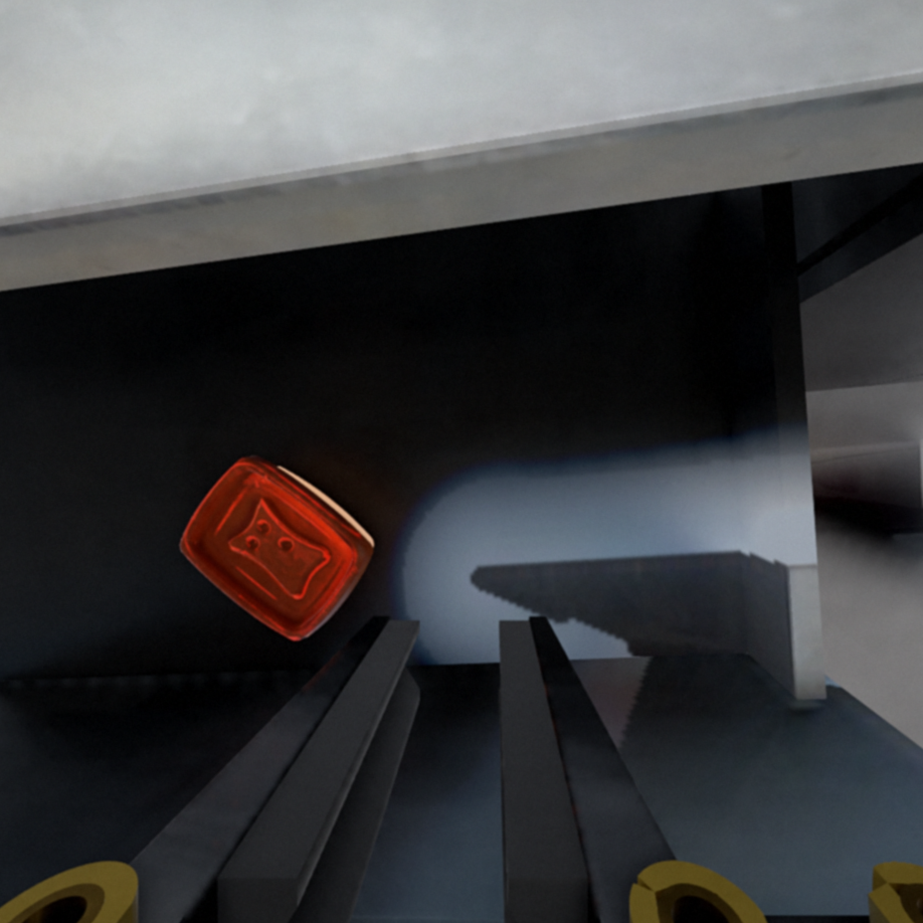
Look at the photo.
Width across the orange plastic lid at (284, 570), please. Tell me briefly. Just about 11.0cm.
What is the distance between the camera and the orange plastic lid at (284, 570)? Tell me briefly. Close to 27.6cm.
